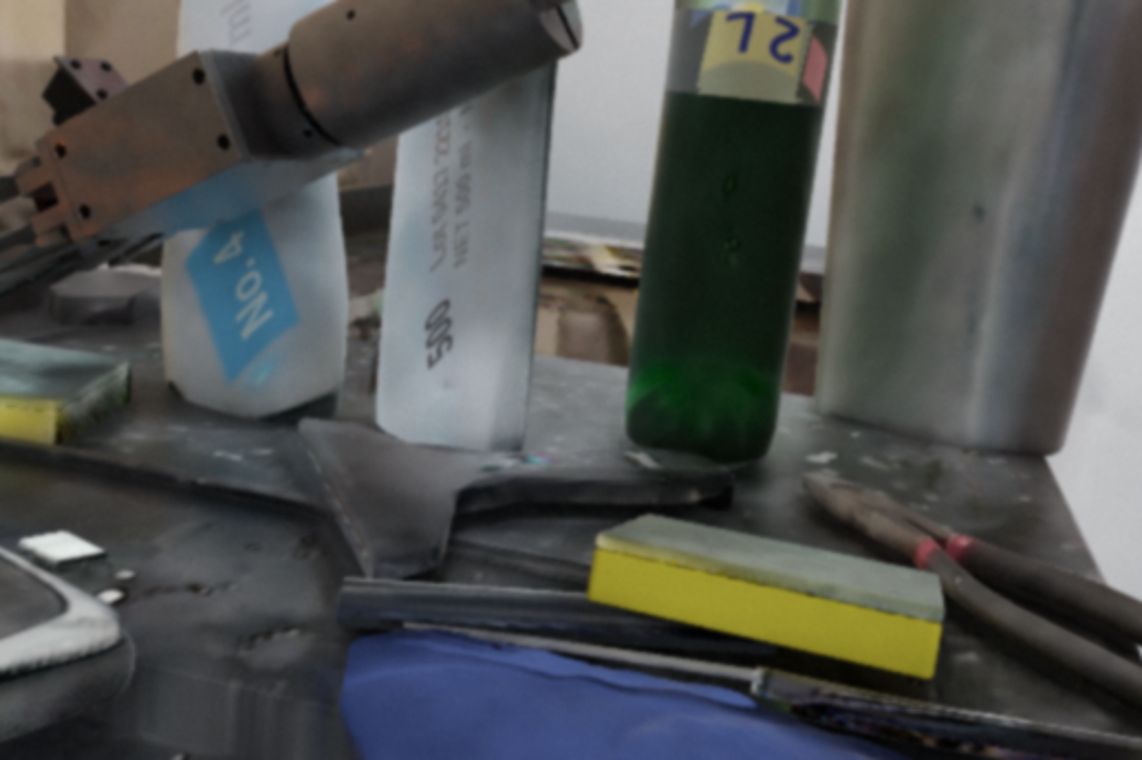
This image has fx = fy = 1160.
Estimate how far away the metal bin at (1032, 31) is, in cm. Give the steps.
Actual size ≈ 15.0 cm
Edges: (836, 139), (1141, 160)
Apparent size = √((1141 - 836)² + (160 - 139)²) = 306 px
Depth = focal length × actual size / apparent size = 1160 × 15.0 / 306 = 56.9 cm
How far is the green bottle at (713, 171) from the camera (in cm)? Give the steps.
Actual size ≈ 7.2 cm
Edges: (654, 163), (813, 186)
Apparent size = √((813 - 654)² + (186 - 163)²) = 161 px
Depth = focal length × actual size / apparent size = 1160 × 7.2 / 161 = 51.9 cm
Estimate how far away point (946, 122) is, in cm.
58.7
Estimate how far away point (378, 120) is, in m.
0.395
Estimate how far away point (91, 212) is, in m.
0.412
